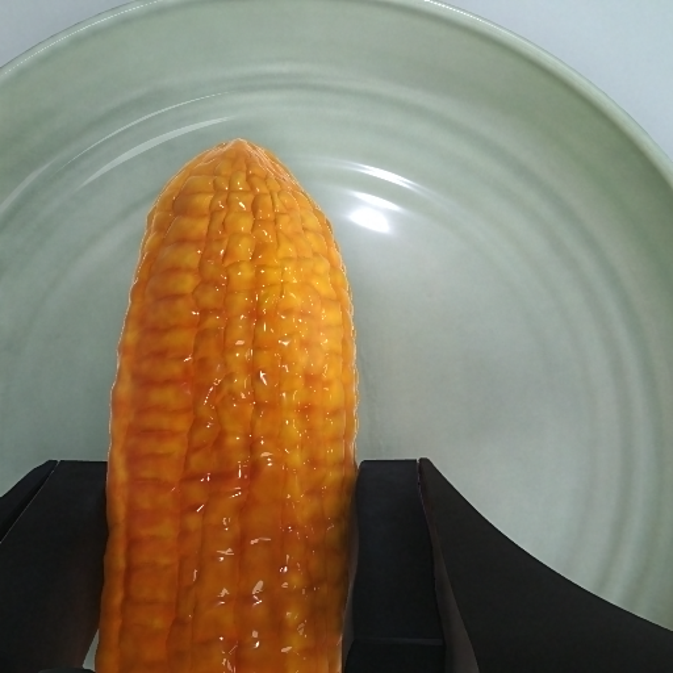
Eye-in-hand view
the spot at column 413, row 475 distance to camera ... 10.3 cm
measured depth of the spot at column 660, row 159 ... 12.7 cm
the spot at column 155, row 214 or the spot at column 125, row 138 farther away ... the spot at column 125, row 138
depth of the spot at column 299, row 96 ... 15.3 cm
viewer distance to the spot at column 497, row 262 ... 14.9 cm
